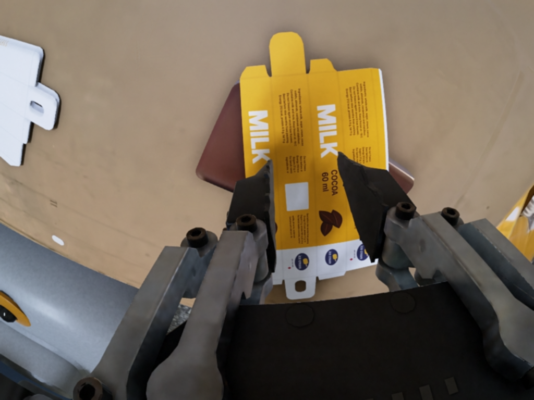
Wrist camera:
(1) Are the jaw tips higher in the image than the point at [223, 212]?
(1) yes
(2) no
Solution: 1
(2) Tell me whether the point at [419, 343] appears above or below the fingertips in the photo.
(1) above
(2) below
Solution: 2
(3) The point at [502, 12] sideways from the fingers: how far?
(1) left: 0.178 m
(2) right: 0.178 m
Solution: 2
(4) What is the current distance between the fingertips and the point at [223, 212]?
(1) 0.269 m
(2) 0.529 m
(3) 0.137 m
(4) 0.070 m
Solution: 3
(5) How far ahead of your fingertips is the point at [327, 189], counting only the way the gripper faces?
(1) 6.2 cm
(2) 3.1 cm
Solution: 1
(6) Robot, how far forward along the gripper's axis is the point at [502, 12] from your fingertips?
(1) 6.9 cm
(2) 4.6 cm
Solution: 1
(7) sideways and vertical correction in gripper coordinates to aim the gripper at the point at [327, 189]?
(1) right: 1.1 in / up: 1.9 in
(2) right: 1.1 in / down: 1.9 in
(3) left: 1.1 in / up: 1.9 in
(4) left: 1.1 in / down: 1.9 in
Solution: 2
